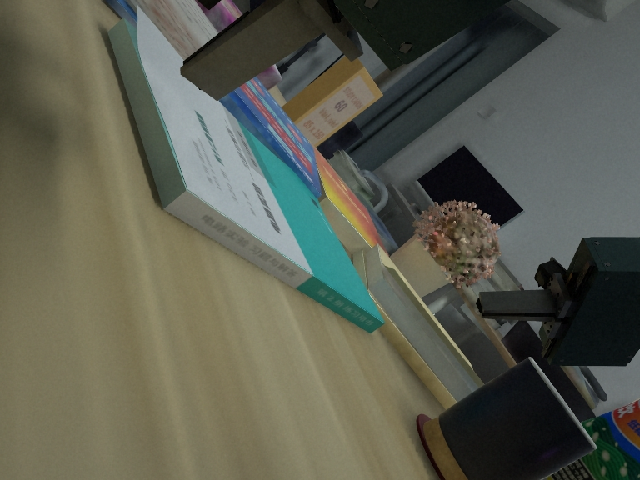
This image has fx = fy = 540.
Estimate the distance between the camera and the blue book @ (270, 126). 57.5 cm
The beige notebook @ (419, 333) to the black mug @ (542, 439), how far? 18.0 cm
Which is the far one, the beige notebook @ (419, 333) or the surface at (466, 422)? the beige notebook @ (419, 333)
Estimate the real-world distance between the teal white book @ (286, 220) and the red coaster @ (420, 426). 19.6 cm
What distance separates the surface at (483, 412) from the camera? 39.9 cm
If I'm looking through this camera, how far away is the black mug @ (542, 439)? 37.6 cm
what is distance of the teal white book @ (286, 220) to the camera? 41.8 cm
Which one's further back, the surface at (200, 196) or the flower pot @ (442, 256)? the flower pot @ (442, 256)
